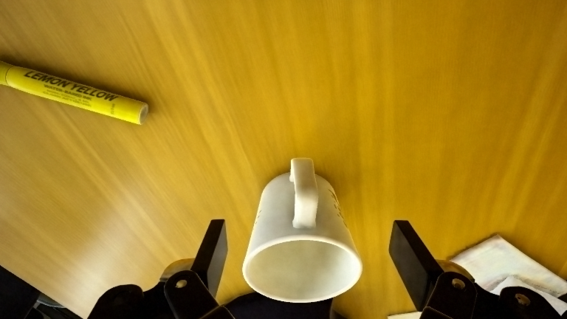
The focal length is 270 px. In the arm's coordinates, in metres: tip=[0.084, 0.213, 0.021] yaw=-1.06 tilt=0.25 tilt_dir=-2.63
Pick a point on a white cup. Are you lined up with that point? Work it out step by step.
White cup: at (302, 210)
Where the gripper would land: (298, 127)
Error right in the image ≈ 0.000 m
Error up in the image ≈ -0.018 m
Image right, in the arm's axes = (cos(yaw), sin(yaw)) = (cos(-1.06), sin(-1.06)) = (0.489, -0.872)
Image up, in the arm's axes = (-sin(yaw), cos(yaw)) = (0.872, 0.489)
Move = error right * image right + error up * image up = 0.000 * (0.489, -0.872) + (-0.018) * (0.872, 0.489) = (-0.016, -0.009) m
New position = tip + move = (0.084, 0.213) + (-0.016, -0.009) = (0.068, 0.204) m
Distance to move = sqrt((-0.016)^2 + (-0.009)^2) = 0.018 m
Lined up (within 0.02 m)? 0.018 < 0.02, so yes
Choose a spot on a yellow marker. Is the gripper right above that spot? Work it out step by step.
Yellow marker: at (43, 83)
Where the gripper would land: (298, 127)
Error right in the image ≈ -0.189 m
Error up in the image ≈ 0.047 m
Image right, in the arm's axes = (cos(yaw), sin(yaw)) = (cos(-1.06), sin(-1.06)) = (0.489, -0.872)
Image up, in the arm's axes = (-sin(yaw), cos(yaw)) = (0.872, 0.489)
Move = error right * image right + error up * image up = -0.189 * (0.489, -0.872) + 0.047 * (0.872, 0.489) = (-0.051, 0.188) m
New position = tip + move = (0.084, 0.213) + (-0.051, 0.188) = (0.033, 0.401) m
Distance to move = sqrt((-0.051)^2 + 0.188^2) = 0.195 m
Lined up (within 0.02 m)? 0.195 >= 0.02, so no
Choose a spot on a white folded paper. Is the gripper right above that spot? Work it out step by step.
White folded paper: at (483, 265)
Where the gripper would land: (298, 127)
Error right in the image ≈ 0.245 m
Error up in the image ≈ -0.198 m
Image right, in the arm's axes = (cos(yaw), sin(yaw)) = (cos(-1.06), sin(-1.06)) = (0.489, -0.872)
Image up, in the arm's axes = (-sin(yaw), cos(yaw)) = (0.872, 0.489)
Move = error right * image right + error up * image up = 0.245 * (0.489, -0.872) + (-0.198) * (0.872, 0.489) = (-0.053, -0.310) m
New position = tip + move = (0.084, 0.213) + (-0.053, -0.310) = (0.031, -0.097) m
Distance to move = sqrt((-0.053)^2 + (-0.310)^2) = 0.314 m
Lined up (within 0.02 m)? 0.314 >= 0.02, so no
